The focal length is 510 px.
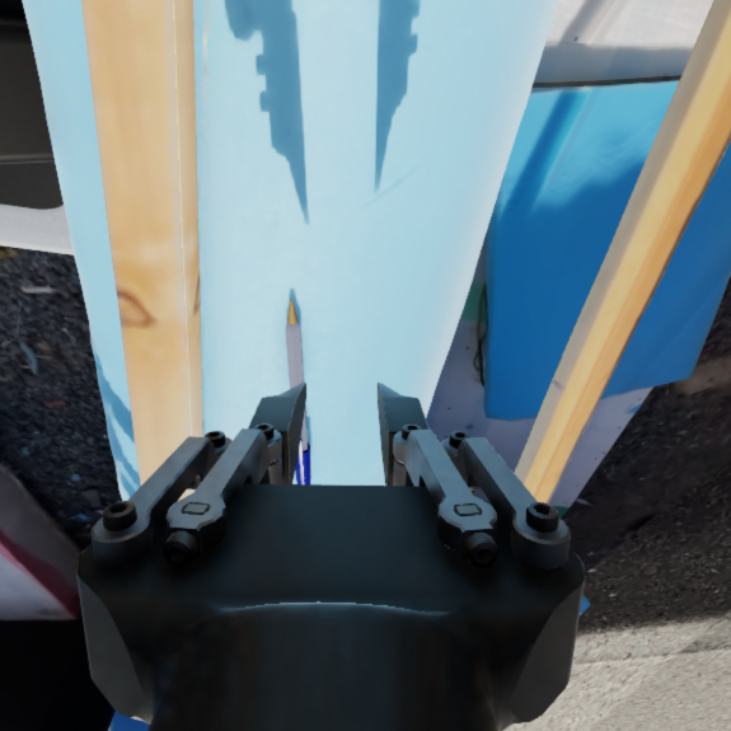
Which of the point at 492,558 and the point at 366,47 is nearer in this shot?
the point at 492,558

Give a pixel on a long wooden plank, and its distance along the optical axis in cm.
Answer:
[146,61], 15.8 cm

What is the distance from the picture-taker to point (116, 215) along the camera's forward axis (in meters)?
0.189

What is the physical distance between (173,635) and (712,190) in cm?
89.3

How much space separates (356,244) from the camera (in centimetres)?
23.6

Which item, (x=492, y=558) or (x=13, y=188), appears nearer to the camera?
(x=492, y=558)

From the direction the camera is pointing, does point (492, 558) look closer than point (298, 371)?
Yes

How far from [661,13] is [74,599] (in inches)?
78.29

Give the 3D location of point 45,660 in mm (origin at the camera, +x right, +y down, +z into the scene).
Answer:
(-949, 866, 1559)

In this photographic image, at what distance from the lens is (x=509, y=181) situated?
0.699m

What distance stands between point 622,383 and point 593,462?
1.099 feet

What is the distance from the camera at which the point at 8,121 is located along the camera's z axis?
18.94 inches

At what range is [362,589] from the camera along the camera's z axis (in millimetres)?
90

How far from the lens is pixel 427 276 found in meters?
0.279

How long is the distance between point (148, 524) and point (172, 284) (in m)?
0.135

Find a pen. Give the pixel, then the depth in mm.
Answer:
(293, 354), 254 mm

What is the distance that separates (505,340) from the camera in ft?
2.765

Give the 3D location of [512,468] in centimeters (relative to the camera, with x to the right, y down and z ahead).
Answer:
(34.7, 23.8, 124.4)

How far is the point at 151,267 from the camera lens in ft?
0.667
